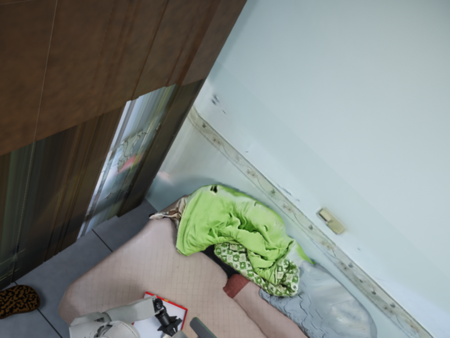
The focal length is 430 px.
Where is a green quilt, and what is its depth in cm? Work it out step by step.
Pixel: (270, 248)
Edges: (183, 211), (300, 262)
Size in pixels = sqrt((300 - 183)**2 + (262 - 211)**2) = 128 px
Real size ~ 77.7 cm
Distance = focal length * real size / size in pixels = 430 * 77.7 / 128 = 261.0 cm
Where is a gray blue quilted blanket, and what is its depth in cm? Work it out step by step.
Pixel: (318, 306)
Edges: (302, 332), (342, 284)
Size in pixels = sqrt((342 - 302)**2 + (332 - 284)**2) = 62 px
Real size ~ 38.2 cm
Distance = focal length * real size / size in pixels = 430 * 38.2 / 62 = 264.9 cm
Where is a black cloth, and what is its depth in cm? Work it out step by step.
Pixel: (208, 250)
Edges: (205, 248), (233, 274)
Size in pixels = sqrt((233 - 205)**2 + (274 - 248)**2) = 38 px
Real size ~ 23.5 cm
Distance = focal length * real size / size in pixels = 430 * 23.5 / 38 = 265.9 cm
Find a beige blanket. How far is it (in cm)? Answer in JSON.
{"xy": [176, 212], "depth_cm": 274.9}
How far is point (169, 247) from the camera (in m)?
2.706
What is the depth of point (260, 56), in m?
2.280
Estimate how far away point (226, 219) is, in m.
2.635
